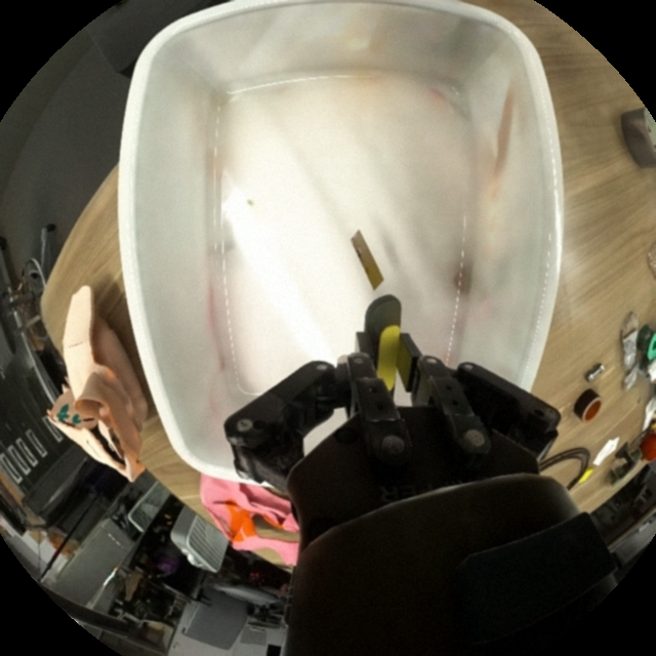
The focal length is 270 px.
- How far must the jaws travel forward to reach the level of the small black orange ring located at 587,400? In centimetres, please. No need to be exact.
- Approx. 4 cm.
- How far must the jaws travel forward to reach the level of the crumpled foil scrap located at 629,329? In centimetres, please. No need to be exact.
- Approx. 5 cm.
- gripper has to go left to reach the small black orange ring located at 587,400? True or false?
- False.
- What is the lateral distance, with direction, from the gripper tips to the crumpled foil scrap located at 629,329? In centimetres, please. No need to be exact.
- Approximately 38 cm to the right.
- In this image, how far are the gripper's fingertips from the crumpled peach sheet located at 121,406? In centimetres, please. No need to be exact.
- The gap is 27 cm.
